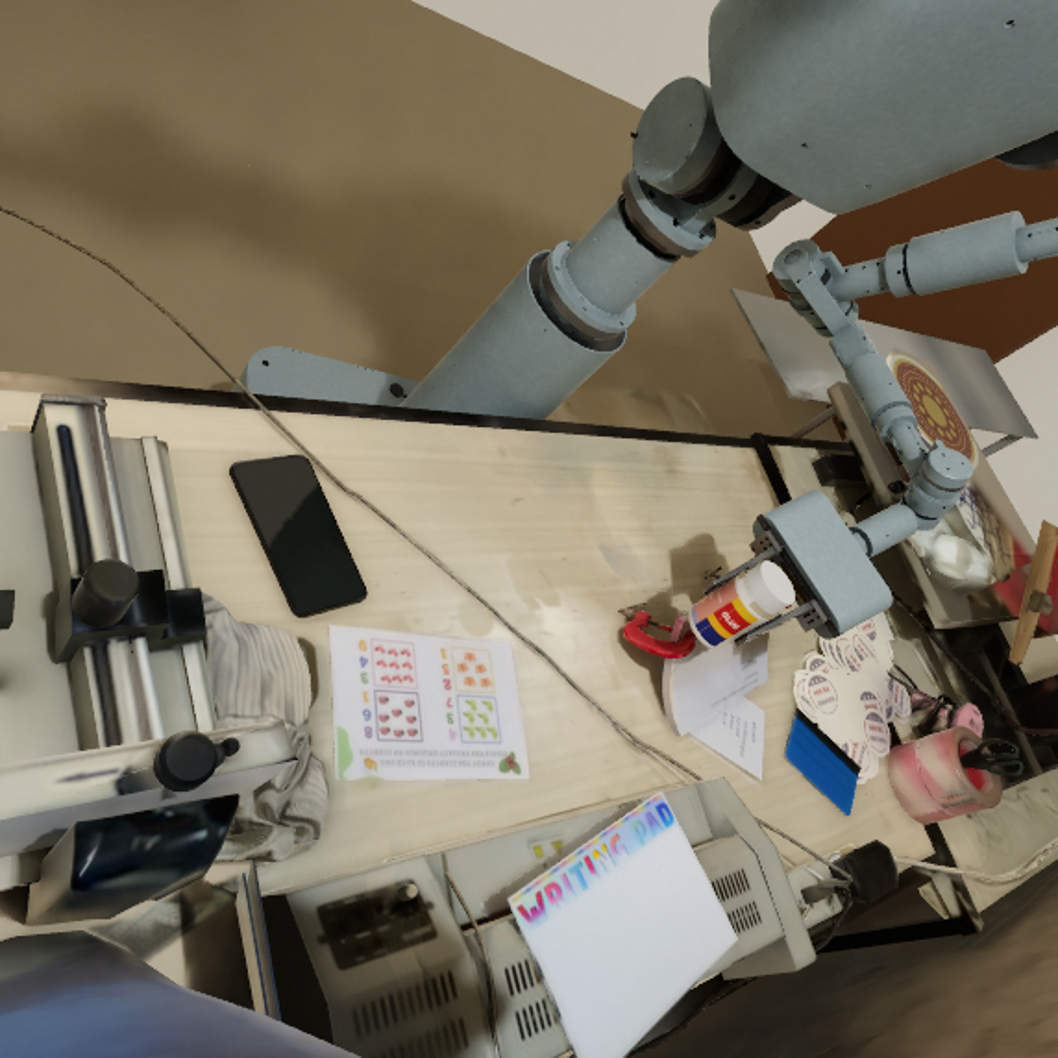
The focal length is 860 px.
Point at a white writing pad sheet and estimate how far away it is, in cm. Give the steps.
Pixel: (642, 909)
Endpoints: (578, 849), (665, 1015)
Apparent size = sqrt((665 - 578)^2 + (1015 - 849)^2) = 187 px
Physical size ≈ 15.2 cm
Depth = focal length * physical size / apparent size = 860 * 15.2 / 187 = 69.9 cm
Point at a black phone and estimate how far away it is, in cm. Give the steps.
Pixel: (298, 496)
Endpoints: (265, 459), (333, 609)
Apparent size = sqrt((333 - 265)^2 + (609 - 459)^2) = 165 px
Physical size ≈ 17.0 cm
Depth = focal length * physical size / apparent size = 860 * 17.0 / 165 = 88.6 cm
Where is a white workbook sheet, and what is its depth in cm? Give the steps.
Pixel: (394, 716)
Endpoints: (429, 634), (429, 780)
Apparent size = 780 - 634 = 146 px
Physical size ≈ 14.9 cm
Depth = focal length * physical size / apparent size = 860 * 14.9 / 146 = 87.8 cm
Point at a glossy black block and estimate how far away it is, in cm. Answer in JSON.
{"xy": [121, 870], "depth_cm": 49.3}
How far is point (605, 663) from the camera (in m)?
1.028
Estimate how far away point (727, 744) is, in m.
1.082
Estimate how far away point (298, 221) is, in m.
2.108
